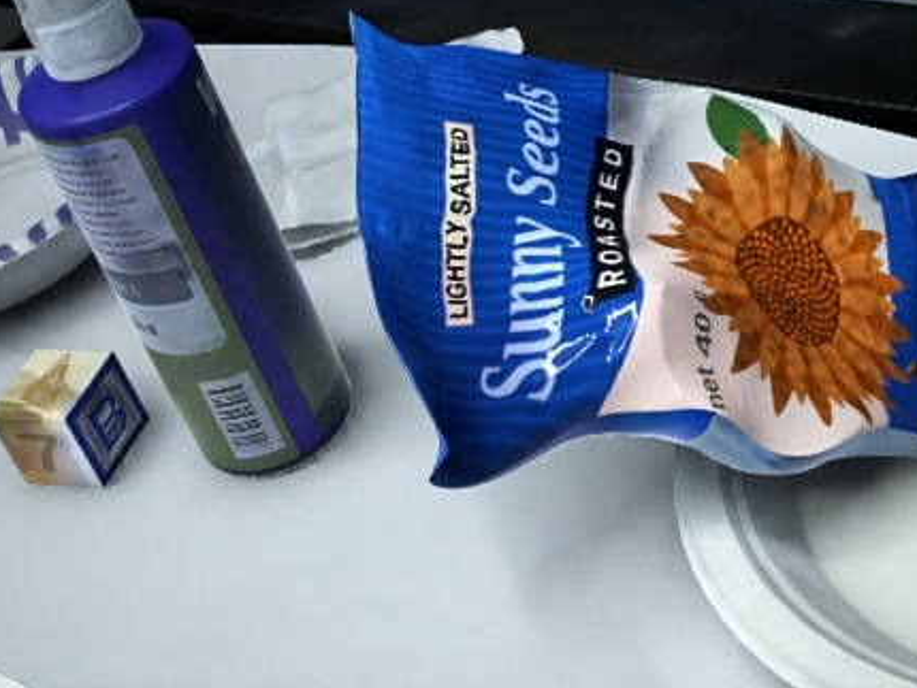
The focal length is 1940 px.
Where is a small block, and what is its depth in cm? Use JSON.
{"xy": [77, 414], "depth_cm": 58.9}
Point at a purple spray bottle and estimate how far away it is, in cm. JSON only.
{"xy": [214, 326], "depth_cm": 55.1}
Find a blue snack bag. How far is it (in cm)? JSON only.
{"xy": [542, 318], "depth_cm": 48.1}
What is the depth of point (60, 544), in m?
0.58
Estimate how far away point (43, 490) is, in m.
0.61
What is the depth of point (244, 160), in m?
0.55
